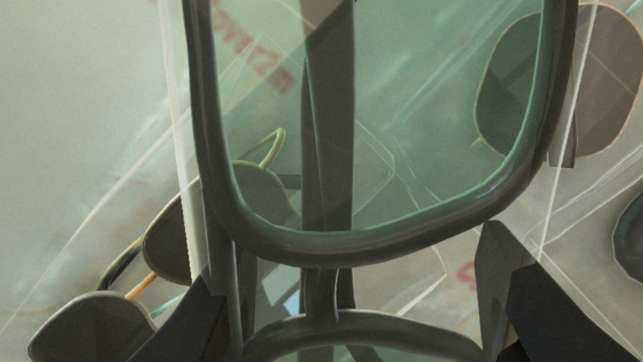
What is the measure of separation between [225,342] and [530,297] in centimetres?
4.9

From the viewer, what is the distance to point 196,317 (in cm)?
8.9

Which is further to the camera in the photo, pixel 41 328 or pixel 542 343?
pixel 41 328

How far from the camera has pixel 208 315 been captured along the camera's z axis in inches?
3.54

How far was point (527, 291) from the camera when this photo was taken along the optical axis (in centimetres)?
9.4

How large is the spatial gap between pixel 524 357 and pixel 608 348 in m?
0.030

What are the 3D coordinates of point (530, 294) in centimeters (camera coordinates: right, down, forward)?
(3.3, 1.8, 9.3)

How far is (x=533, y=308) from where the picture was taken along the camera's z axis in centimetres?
9.1

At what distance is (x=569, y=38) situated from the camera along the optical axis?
0.266 feet

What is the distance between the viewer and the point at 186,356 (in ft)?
0.267

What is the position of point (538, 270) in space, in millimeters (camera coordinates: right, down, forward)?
(37, 15, 100)

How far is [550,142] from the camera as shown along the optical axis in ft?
0.289

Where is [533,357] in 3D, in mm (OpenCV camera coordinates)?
(33, 27, 92)

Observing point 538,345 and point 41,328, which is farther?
point 41,328

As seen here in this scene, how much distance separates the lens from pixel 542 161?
0.089 meters

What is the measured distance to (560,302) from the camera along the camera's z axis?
9.2 centimetres

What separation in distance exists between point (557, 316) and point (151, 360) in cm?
5.9

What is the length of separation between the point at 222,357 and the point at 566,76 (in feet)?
0.218
